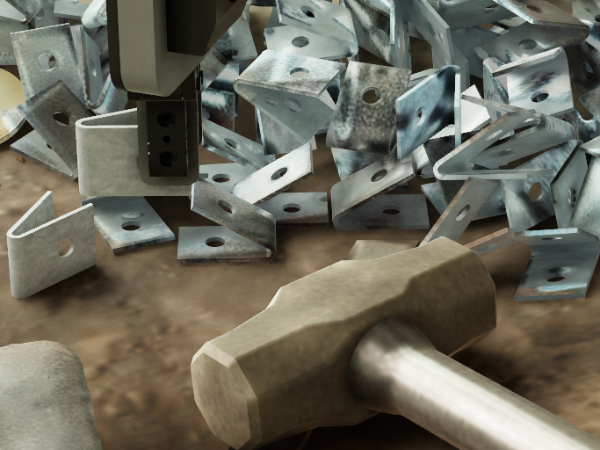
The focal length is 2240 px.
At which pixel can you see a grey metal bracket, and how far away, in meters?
(28, 244), 0.922 meters

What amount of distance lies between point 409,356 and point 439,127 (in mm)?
216

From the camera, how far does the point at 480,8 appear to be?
1.049 metres

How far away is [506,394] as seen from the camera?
0.776 metres

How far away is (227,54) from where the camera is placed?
106.7 cm

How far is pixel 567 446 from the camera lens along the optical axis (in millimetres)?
744

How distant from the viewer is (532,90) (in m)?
1.012

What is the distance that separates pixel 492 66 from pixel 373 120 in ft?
0.291

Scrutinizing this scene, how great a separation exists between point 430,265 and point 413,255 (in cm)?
1.1

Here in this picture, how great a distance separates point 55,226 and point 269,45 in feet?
0.602

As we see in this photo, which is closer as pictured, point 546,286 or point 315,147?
point 546,286

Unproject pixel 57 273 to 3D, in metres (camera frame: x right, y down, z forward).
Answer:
(-0.102, 0.020, 0.940)

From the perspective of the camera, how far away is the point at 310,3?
106.2 cm

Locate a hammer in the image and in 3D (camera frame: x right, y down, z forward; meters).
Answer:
(285,384), at (-0.005, 0.057, 0.803)

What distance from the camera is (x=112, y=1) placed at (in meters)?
0.288

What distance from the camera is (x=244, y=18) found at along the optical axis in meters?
1.082

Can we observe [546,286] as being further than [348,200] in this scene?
No

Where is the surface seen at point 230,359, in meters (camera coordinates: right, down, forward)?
(-0.025, 0.048, 0.801)

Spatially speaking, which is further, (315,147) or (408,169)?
(315,147)
